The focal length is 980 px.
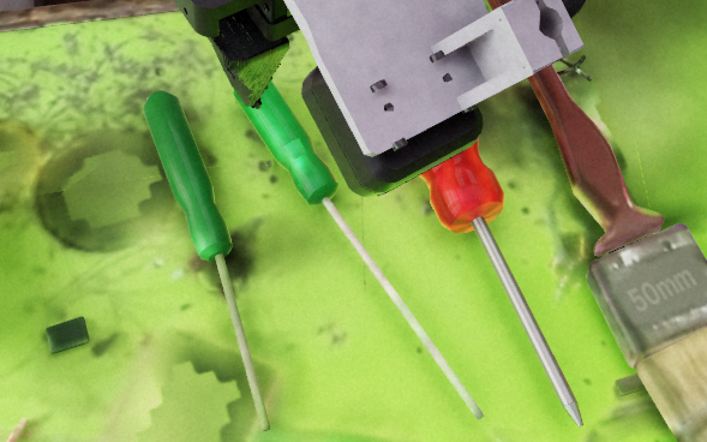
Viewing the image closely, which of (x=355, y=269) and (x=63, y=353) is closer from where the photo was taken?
(x=63, y=353)

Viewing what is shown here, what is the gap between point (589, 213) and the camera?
1.416 ft

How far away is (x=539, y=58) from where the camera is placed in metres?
0.259

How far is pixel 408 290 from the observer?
413mm

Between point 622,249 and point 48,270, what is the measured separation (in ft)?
0.786

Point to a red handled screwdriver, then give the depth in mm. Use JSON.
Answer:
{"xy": [466, 199], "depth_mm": 403}

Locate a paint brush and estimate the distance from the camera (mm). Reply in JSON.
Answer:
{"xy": [700, 354], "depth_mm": 399}

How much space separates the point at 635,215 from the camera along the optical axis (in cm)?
42.7

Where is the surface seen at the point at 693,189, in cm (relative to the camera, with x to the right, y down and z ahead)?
(15.4, -1.4, 45.1)

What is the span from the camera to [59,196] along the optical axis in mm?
418

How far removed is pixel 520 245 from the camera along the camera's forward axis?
1.406ft

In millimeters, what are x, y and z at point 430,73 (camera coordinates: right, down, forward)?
(21, -41, 275)

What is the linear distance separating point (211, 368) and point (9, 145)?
0.138m

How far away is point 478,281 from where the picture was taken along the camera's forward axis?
0.418 m

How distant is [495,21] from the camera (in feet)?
0.860

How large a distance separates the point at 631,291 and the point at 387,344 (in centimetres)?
10.3

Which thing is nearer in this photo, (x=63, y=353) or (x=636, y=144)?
(x=63, y=353)

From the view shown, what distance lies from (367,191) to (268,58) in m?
0.058

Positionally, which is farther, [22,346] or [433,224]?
[433,224]

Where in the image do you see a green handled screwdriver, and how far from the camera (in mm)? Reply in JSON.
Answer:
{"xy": [295, 147], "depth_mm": 421}
